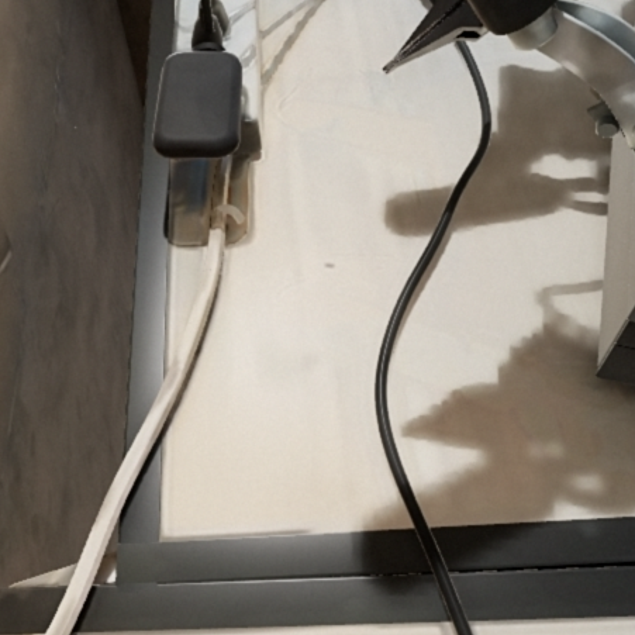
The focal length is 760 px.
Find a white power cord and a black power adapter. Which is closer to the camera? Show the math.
White power cord: pixel (176, 372), depth ≈ 39.1 cm
Black power adapter: pixel (196, 117), depth ≈ 43.4 cm
Compare the depths: 39.1 < 43.4
Closer to the camera: white power cord
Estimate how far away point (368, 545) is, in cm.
34.0
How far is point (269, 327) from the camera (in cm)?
41.3
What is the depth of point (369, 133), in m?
0.493
